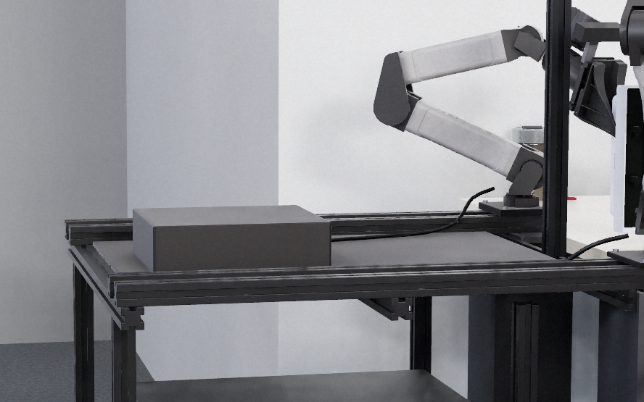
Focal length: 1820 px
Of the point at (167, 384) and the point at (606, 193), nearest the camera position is the point at (167, 384).
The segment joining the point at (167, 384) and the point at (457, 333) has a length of 3 ft.
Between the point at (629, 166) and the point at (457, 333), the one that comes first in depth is the point at (629, 166).
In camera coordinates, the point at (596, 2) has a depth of 12 ft.
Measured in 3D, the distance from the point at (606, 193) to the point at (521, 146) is 2 ft.
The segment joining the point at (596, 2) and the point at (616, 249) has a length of 4 ft.
